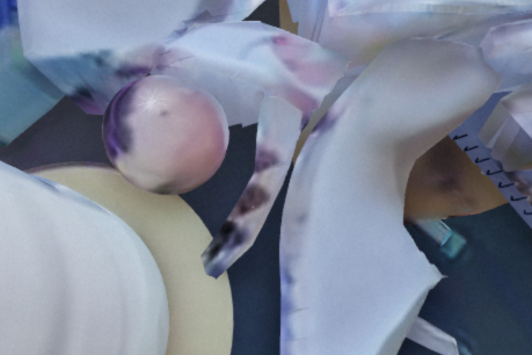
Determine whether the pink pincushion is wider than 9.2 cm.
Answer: No
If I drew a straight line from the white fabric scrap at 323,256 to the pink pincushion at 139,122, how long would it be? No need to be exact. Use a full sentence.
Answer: The 3D distance between the white fabric scrap at 323,256 and the pink pincushion at 139,122 comes to 7 cm.
